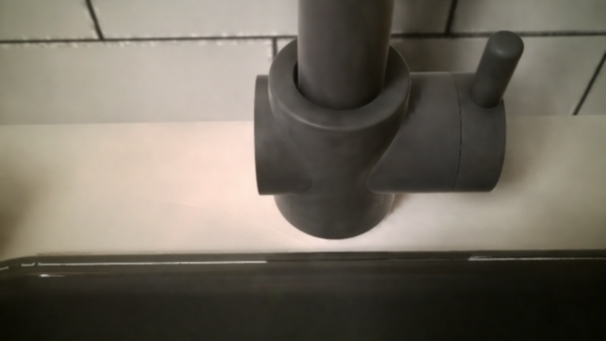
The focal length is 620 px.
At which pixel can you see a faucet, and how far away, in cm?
(373,151), 14.7 cm

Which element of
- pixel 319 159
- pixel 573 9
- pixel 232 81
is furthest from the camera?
pixel 232 81

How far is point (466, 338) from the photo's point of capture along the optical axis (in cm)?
18.0

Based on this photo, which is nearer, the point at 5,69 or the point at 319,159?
the point at 319,159

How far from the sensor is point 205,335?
0.179 metres

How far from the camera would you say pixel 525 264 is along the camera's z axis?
164 mm

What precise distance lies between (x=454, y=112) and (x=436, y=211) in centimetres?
4.1

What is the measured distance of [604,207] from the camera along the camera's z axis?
0.594 ft

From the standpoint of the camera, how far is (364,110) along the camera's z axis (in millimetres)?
141

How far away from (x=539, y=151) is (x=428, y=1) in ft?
0.208

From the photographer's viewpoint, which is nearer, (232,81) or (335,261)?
(335,261)

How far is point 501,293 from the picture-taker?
0.548 feet

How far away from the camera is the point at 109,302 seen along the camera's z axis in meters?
0.170

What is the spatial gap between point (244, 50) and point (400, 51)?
4.6 centimetres

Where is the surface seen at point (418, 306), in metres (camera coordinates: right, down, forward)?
(0.032, 0.038, 0.171)

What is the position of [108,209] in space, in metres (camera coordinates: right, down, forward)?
(-0.058, 0.012, 0.183)

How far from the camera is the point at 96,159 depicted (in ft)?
0.640
